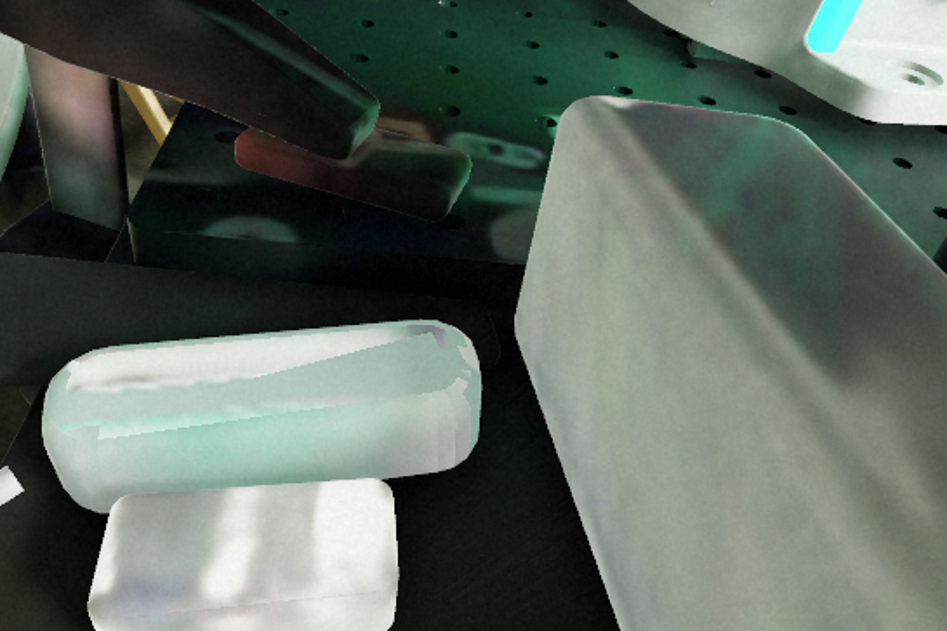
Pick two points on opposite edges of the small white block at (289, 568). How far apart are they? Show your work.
Actual span ≈ 3.7 cm
Edge pixels: (93, 581), (397, 561)
Span in pixels = √((397 - 93)² + (581 - 561)²) = 305 px
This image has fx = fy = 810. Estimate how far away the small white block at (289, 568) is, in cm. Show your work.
Distance = focal length · actual span / span in pixels = 810 · 3.7 / 305 = 9.8 cm
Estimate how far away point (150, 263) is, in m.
0.16
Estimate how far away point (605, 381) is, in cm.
11.8
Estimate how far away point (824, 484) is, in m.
0.08
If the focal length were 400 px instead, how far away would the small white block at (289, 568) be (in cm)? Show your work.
Distance = focal length · actual span / span in pixels = 400 · 3.7 / 305 = 4.9 cm
